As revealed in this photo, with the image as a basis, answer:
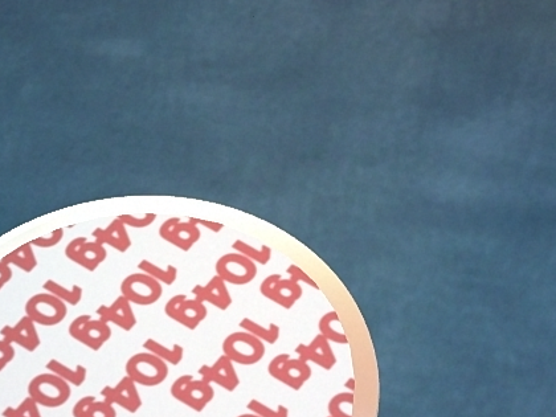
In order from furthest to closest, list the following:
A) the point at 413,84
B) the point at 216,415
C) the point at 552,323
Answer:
the point at 413,84, the point at 552,323, the point at 216,415

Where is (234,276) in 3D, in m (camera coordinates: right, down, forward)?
(-0.006, 0.010, 0.402)

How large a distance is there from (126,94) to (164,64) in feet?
0.045

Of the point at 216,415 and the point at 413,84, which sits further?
the point at 413,84

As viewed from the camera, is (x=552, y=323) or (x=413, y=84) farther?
(x=413, y=84)

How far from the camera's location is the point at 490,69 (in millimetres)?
689

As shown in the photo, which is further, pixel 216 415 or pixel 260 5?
pixel 260 5

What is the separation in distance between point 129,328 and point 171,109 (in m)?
0.292

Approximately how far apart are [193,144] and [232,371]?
29.0 cm

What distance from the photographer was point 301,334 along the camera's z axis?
39.5 centimetres

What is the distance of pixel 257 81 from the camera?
0.690m

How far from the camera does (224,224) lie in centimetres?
40.8

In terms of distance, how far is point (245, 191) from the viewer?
0.669 m

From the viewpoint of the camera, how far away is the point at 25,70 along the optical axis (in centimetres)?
69.5

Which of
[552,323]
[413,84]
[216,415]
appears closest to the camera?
[216,415]

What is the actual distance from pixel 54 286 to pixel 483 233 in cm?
26.9

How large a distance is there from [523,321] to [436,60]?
84mm

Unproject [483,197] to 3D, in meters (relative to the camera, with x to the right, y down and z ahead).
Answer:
(0.051, -0.003, 0.664)

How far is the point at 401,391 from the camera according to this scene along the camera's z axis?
2.069 ft

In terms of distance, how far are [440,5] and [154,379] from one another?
0.327 m

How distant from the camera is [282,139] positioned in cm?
67.8

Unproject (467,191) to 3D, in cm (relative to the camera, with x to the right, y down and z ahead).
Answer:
(4.7, -0.4, 66.6)

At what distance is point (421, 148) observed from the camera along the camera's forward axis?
0.674 meters
